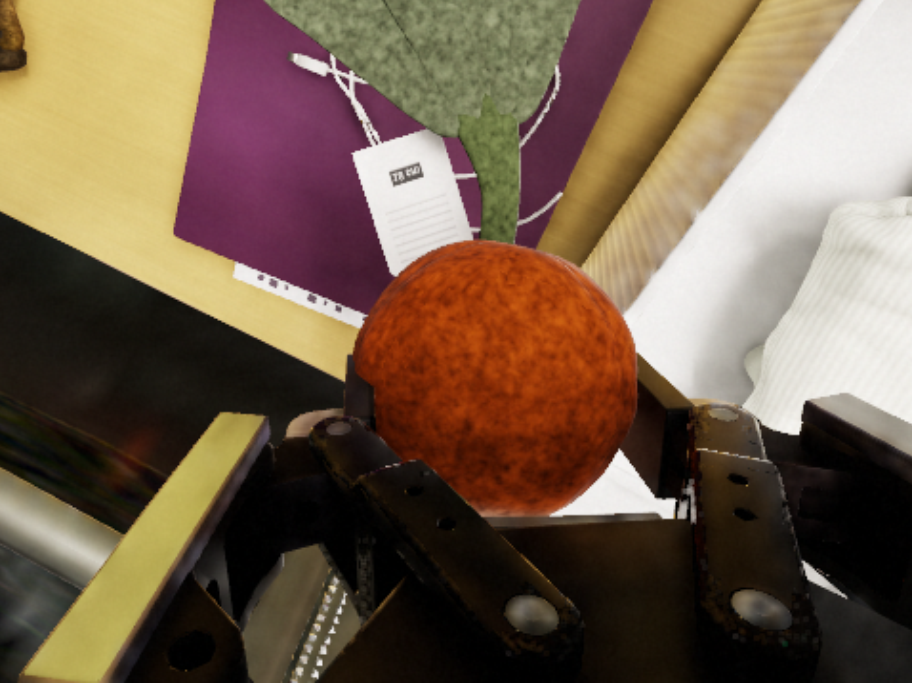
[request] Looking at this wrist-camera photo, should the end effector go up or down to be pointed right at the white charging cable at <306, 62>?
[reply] up
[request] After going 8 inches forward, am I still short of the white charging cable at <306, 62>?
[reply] yep
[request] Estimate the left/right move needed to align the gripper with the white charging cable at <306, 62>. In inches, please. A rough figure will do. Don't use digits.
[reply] left by three inches
